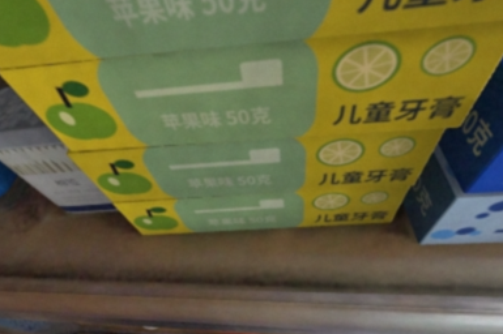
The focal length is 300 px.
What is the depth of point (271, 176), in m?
0.131
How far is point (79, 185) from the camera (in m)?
0.175
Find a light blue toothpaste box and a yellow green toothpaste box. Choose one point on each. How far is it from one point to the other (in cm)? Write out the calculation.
Light blue toothpaste box: at (440, 208), depth: about 13.1 cm
Yellow green toothpaste box: at (200, 179), depth: about 13.5 cm
Difference across the image: about 10.6 cm
Depth difference = 13.5 - 13.1 = 0.4 cm
Total distance = sqrt(difference across the image^2 + depth difference^2) = sqrt(10.6^2 + 0.4^2) = 10.6 cm
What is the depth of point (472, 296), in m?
0.139
